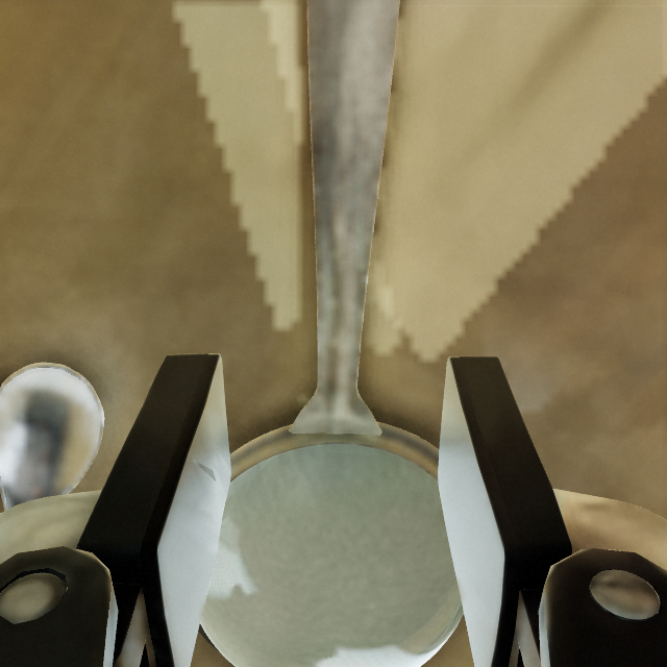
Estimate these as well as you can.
Need depth of the spot at pixel (344, 354) from the camera.
[a] 24 cm
[b] 16 cm
[b]
depth from camera for the spot at pixel (129, 423)
[a] 27 cm
[b] 18 cm
[b]
Depth order question: does the spot at pixel (199, 656) come after the spot at pixel (427, 232) going away from the camera?
[a] Yes
[b] No
[a]
Depth reading at the spot at pixel (201, 212)?
[a] 34 cm
[b] 16 cm
[b]
Give the depth of the spot at pixel (24, 466) relative to the camera.
[a] 18 cm
[b] 25 cm
[a]
how about the spot at pixel (406, 0), is it farther than 6 cm from the camera
[a] Yes
[b] No
[a]
What is the true 3D distance from the spot at pixel (406, 0) to the spot at pixel (201, 212)?
[a] 6 cm
[b] 4 cm
[c] 3 cm
[a]
